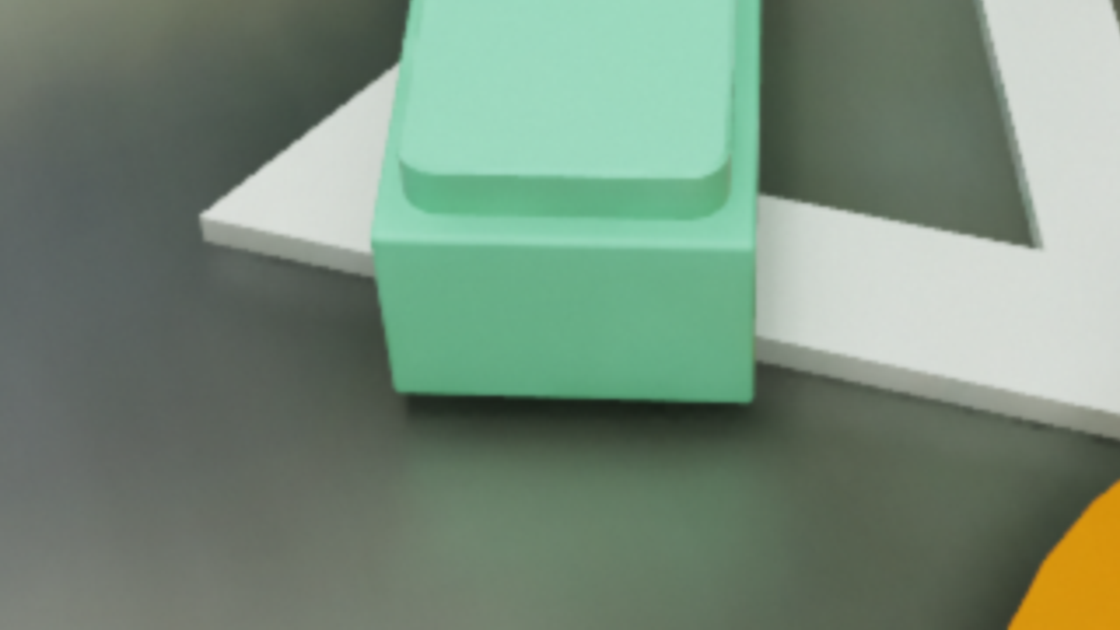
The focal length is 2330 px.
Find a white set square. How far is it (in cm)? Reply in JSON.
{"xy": [1111, 355], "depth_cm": 17.5}
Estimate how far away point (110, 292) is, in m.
0.189
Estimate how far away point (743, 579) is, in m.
0.167
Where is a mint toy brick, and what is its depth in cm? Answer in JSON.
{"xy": [544, 54], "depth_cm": 16.8}
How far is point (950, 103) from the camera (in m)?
0.200
